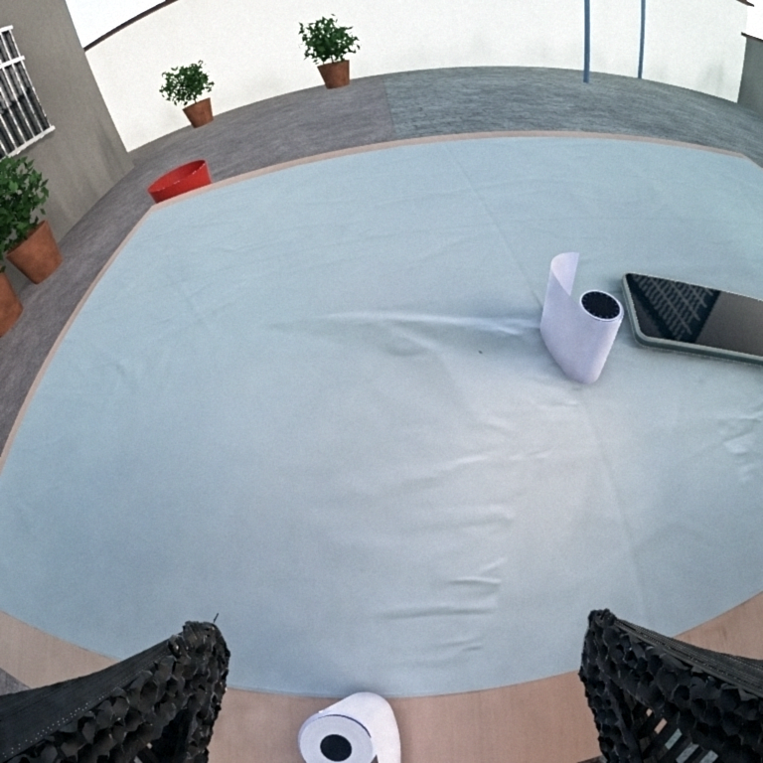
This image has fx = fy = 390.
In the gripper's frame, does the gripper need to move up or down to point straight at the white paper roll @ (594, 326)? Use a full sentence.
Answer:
For pointing at the white paper roll @ (594, 326), the required vertical shift in the gripper frame is up.
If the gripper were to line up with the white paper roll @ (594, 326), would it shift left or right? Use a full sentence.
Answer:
With the gripper as reference, the white paper roll @ (594, 326) sits to the right.
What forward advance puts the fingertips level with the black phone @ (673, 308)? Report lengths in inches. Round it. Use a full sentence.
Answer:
Ignoring sideways offset, the black phone @ (673, 308) is ahead of the fingertips along the tool axis by 7 inches.
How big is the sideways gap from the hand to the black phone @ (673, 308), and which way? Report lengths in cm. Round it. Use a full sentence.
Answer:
The left/right displacement of the black phone @ (673, 308) relative to the tool tip is 22 centimetres to the right.
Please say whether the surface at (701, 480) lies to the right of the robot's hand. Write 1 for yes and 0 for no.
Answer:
1
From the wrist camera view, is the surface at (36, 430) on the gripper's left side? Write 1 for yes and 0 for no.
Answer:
1
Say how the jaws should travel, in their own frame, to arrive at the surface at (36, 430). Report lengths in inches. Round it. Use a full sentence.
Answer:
Using the gripper's own axes, the move from the fingertips to the surface at (36, 430) is 14 inches to the left, 1 inch down and 8 inches forward.
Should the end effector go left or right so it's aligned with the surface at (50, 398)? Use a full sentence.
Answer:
In this image, the surface at (50, 398) sits on the gripper's left.
